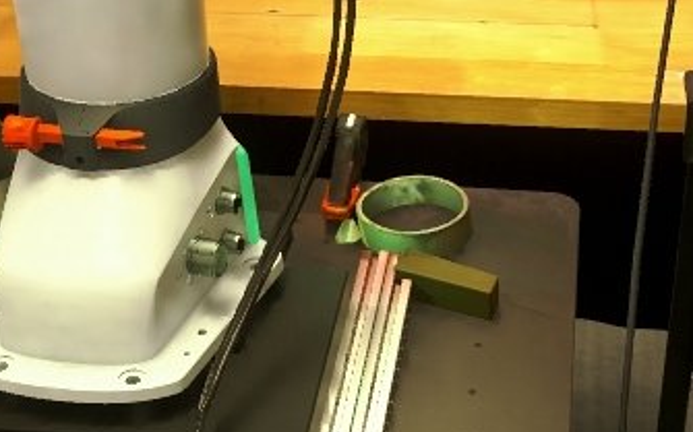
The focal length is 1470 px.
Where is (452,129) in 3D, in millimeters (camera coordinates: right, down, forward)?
(161, -132, 2247)

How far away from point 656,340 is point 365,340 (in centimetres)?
147.9

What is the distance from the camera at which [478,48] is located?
1316 mm

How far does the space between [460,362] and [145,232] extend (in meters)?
0.237

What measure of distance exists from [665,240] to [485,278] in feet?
4.377

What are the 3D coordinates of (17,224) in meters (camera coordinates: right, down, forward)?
(-0.191, 0.005, 0.866)

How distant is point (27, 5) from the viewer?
2.768ft

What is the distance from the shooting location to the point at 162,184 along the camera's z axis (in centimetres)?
86.8

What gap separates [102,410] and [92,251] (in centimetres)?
9.6

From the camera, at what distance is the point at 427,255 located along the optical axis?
102.6cm

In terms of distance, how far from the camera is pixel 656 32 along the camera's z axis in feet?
4.377

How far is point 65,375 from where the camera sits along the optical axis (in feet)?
2.800

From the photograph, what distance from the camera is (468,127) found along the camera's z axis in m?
2.235

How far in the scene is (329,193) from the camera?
1.100 m
